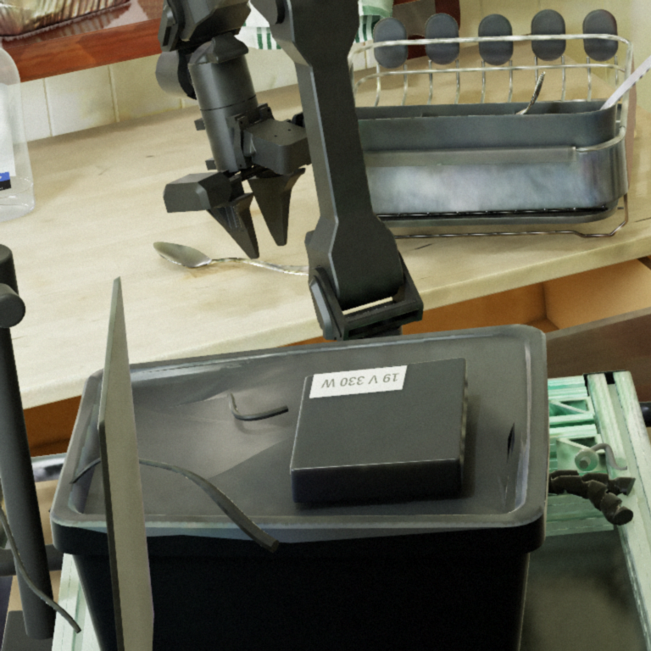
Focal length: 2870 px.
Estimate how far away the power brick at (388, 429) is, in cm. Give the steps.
Physical size ≈ 12.8 cm
Edges: (295, 435), (466, 425)
Apparent size = √((466 - 295)² + (435 - 425)²) = 171 px
Depth = focal length · physical size / apparent size = 2870 · 12.8 / 171 = 214.8 cm
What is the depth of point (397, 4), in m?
3.384
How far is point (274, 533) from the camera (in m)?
2.082
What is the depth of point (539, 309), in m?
3.366
